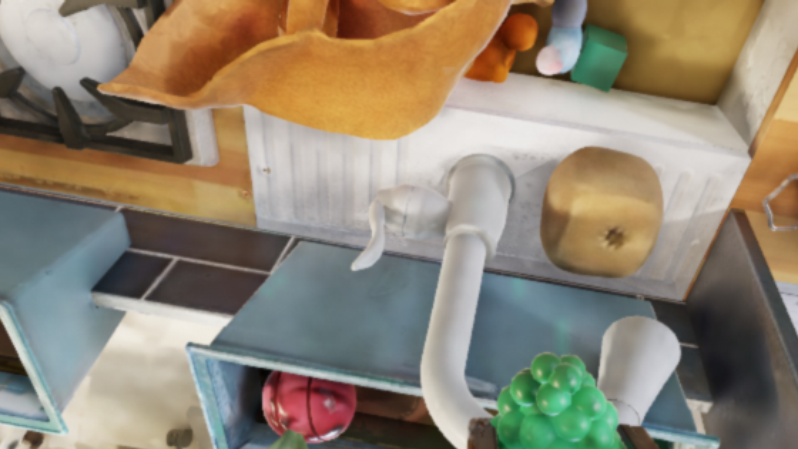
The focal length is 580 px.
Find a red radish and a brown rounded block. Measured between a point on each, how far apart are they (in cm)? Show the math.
Red radish: pixel (285, 402), depth ≈ 30.1 cm
Brown rounded block: pixel (609, 193), depth ≈ 32.2 cm
Offset in the image plane ≈ 20.8 cm
Depth offset = 32.2 − 30.1 = 2.1 cm
Distance = √(offset in the image plane² + depth offset²) = √(20.8² + 2.1²) = 20.9 cm
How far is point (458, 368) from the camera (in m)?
0.251
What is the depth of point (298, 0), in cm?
30.0
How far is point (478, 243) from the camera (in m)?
0.324
